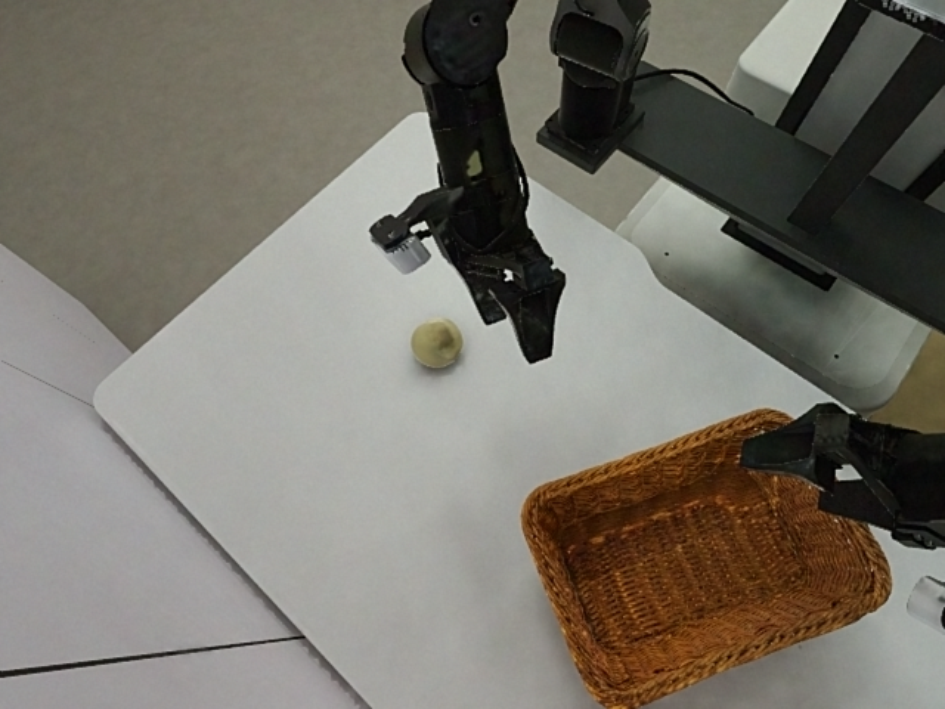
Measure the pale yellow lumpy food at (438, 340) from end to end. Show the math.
True size: about 5.8 cm
Edge pixels: (419, 360), (454, 325)
Apparent size = sqrt((454 - 419)^2 + (360 - 325)^2) = 49 px
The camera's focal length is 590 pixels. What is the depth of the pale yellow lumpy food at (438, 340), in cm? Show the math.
Distance = focal length * true size / apparent size = 590 * 5.8 / 49 = 69.8 cm
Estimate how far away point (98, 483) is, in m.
0.537
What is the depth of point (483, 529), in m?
0.635
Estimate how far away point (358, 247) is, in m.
0.783
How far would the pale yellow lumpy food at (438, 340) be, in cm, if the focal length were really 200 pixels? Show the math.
Distance = focal length * true size / apparent size = 200 * 5.8 / 49 = 23.7 cm
